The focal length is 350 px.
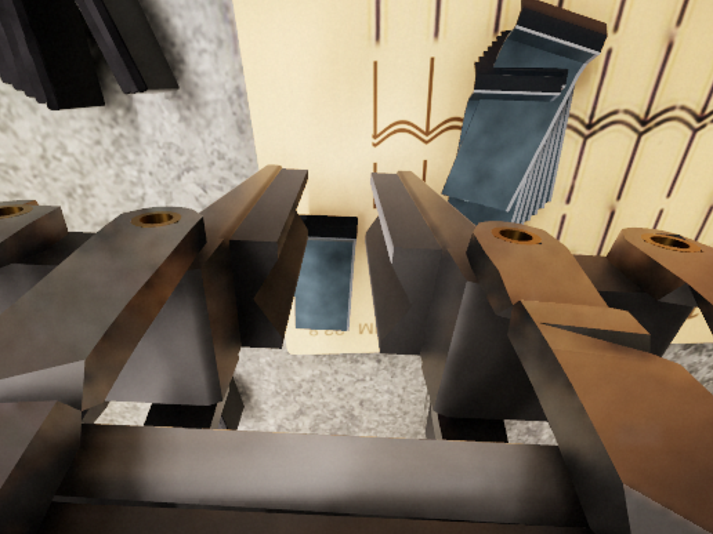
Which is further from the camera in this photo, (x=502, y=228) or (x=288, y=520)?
(x=502, y=228)

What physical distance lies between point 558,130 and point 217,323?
0.12 m

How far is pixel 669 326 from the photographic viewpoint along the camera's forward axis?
4.7 cm

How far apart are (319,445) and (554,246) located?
37 millimetres

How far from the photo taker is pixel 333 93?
0.11 metres

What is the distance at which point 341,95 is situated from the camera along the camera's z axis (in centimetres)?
11.2

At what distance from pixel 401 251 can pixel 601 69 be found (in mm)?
104

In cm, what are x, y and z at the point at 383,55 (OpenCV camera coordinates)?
(0.7, -6.3, 10.8)

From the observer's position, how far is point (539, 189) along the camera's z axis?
12.5cm

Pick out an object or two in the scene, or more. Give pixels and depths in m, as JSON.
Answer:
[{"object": "black strips", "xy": [7, 0], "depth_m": 0.092}]

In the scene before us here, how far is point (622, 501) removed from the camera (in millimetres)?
17

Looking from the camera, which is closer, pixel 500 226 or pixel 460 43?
pixel 500 226

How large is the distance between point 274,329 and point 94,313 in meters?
0.04

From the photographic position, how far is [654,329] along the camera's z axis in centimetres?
4.8

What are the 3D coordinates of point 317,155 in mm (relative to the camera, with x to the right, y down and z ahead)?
(-14, -38, 120)

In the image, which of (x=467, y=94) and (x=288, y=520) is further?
(x=467, y=94)

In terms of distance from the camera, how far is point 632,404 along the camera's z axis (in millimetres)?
22

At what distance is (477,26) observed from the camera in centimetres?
10.6
